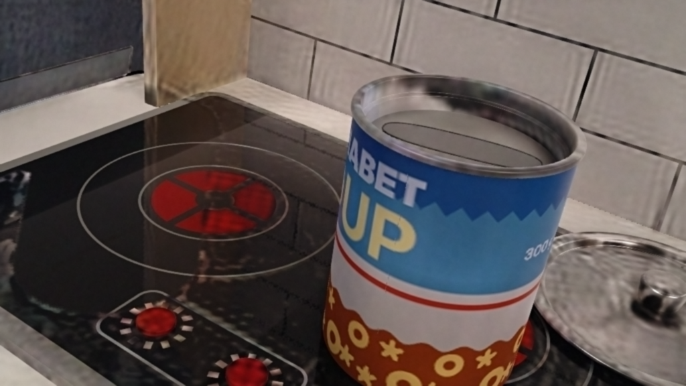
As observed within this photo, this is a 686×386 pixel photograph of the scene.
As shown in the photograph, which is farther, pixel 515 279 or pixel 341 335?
pixel 341 335

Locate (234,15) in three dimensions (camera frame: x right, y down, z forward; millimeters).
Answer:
(-61, -100, 404)

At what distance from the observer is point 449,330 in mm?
197

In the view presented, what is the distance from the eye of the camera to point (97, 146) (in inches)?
12.83

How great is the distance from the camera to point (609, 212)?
34.2cm

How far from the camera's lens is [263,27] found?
41.5 cm

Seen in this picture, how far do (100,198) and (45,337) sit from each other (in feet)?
0.274

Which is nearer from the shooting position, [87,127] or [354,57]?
[87,127]

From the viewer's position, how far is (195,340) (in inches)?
8.81

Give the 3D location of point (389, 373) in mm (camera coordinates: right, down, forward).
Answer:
(14, 52, 208)

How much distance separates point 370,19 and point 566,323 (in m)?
0.194

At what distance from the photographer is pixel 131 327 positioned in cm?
22.5

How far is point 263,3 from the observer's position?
409mm

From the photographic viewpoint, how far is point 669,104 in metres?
0.310

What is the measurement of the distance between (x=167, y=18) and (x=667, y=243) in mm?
263

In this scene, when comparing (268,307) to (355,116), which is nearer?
(355,116)
